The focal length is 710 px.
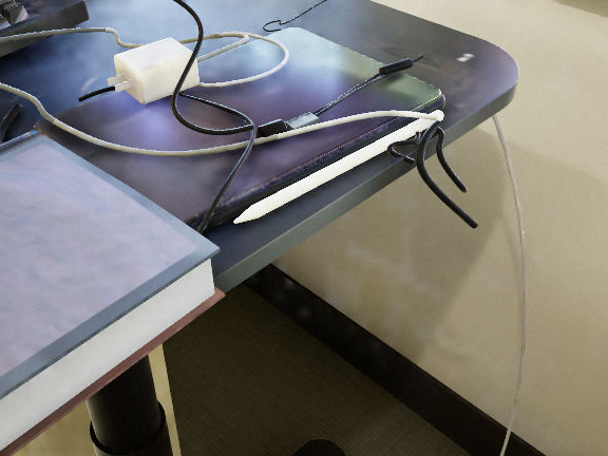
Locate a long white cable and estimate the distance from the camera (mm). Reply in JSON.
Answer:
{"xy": [174, 155], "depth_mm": 492}

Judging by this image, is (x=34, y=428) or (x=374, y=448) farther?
(x=374, y=448)

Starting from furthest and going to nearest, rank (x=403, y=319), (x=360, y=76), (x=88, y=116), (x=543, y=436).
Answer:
1. (x=403, y=319)
2. (x=543, y=436)
3. (x=360, y=76)
4. (x=88, y=116)

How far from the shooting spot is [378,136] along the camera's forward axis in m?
0.526

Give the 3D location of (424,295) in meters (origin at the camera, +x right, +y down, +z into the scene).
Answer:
(0.181, 0.101, 1.074)

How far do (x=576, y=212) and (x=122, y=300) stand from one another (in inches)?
24.51

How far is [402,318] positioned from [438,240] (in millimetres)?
191

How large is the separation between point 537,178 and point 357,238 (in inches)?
14.11

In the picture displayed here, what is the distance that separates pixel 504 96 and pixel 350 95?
134 mm

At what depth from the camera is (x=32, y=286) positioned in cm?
34.0

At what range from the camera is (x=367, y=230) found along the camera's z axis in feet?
3.620

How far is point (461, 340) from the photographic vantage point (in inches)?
41.72

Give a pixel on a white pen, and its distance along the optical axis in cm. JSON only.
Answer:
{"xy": [381, 147], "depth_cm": 51.7}

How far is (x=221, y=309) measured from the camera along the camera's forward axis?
4.604ft

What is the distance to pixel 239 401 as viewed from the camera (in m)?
1.233

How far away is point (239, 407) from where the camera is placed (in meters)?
1.223

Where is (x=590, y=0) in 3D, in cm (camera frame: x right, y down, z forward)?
(27.8, -22.0, 69.7)

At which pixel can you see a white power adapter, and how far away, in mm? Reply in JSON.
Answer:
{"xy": [148, 77], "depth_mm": 527}

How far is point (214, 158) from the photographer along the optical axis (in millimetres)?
492

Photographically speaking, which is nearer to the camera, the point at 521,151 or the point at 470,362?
the point at 521,151
